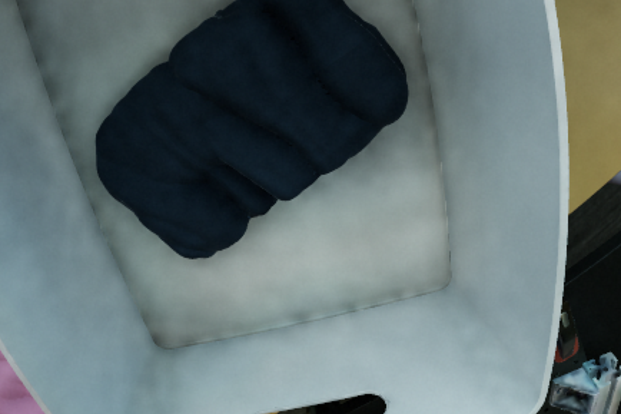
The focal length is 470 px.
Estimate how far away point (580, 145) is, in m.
0.32
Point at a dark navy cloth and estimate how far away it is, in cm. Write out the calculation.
Position in the image: (212, 164)
Opposite edges: (183, 37), (305, 188)
Size in the image = sqrt((305 - 183)^2 + (188 - 37)^2) = 194 px
True size ≈ 12.1 cm
Distance = focal length * true size / size in the image = 470 * 12.1 / 194 = 29.3 cm
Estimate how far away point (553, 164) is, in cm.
17.4
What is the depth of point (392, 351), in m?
0.33
